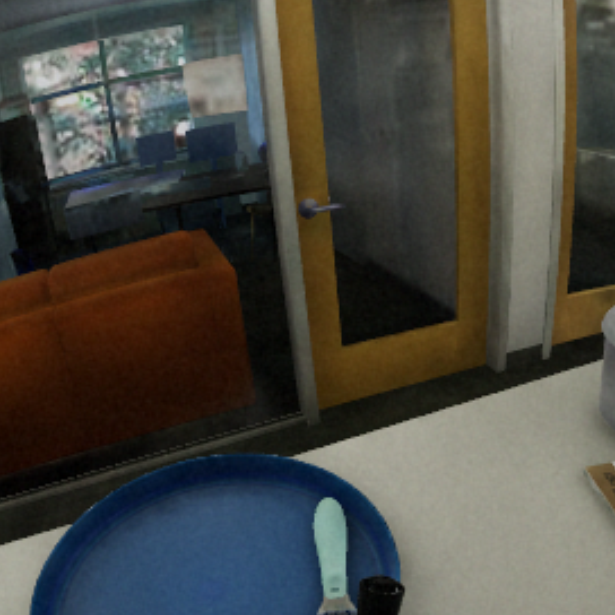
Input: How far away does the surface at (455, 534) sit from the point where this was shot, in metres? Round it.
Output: ~0.36 m
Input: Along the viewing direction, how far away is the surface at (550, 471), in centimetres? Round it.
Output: ~40 cm
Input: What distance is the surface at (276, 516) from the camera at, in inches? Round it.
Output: ~15 in
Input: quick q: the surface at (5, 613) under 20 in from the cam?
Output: yes
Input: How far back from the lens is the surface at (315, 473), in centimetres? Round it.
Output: ~41 cm
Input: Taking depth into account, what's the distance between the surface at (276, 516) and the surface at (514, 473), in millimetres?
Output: ~185 mm
